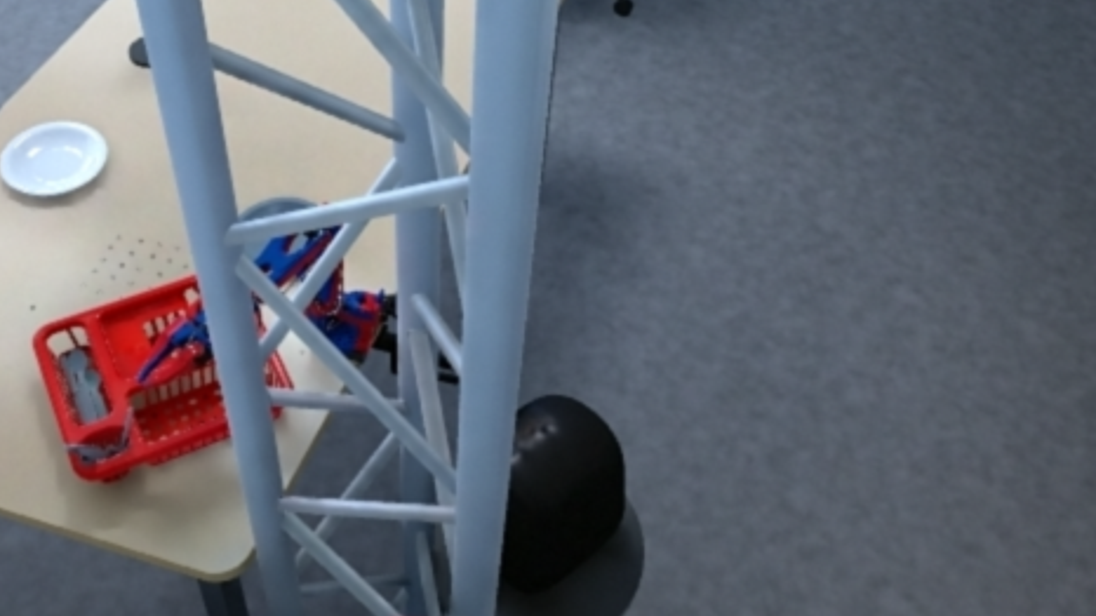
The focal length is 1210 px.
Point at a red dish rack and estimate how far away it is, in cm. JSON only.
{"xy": [116, 320], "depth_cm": 176.8}
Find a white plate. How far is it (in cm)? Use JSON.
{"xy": [41, 172], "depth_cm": 201.5}
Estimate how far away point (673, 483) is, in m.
2.535
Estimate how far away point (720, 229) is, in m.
3.023
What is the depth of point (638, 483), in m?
2.530
